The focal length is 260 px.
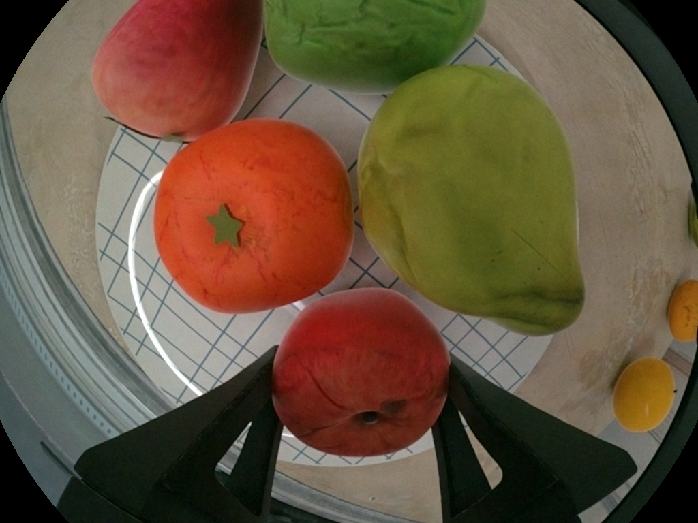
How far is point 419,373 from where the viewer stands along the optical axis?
0.205 ft

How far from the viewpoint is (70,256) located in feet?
0.362

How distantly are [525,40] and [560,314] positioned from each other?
14.8 cm

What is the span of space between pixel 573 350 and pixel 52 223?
39.3 centimetres

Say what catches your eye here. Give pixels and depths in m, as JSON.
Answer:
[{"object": "yellow-green fruit", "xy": [499, 199], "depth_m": 0.041}, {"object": "orange-red round fruit", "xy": [255, 187], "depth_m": 0.050}, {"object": "yellow-orange round fruit", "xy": [618, 391], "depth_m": 0.134}, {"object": "red apple", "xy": [381, 352], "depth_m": 0.062}]

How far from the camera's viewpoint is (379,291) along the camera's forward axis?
0.091 meters

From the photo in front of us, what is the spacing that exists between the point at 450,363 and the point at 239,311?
6.3 cm

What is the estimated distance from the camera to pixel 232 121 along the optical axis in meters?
0.092

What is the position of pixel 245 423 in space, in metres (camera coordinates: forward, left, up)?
(0.052, 0.025, -0.039)

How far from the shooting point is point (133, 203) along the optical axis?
97 millimetres

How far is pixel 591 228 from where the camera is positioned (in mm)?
112

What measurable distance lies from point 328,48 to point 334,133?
0.049 meters

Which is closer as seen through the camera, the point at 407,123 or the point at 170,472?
the point at 170,472

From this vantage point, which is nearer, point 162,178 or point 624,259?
point 162,178

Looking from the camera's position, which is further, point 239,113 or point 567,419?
point 567,419

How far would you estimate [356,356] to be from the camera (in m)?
0.061

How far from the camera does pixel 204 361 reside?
0.397 ft

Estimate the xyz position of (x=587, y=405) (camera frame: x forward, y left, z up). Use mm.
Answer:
(156, -236, -143)
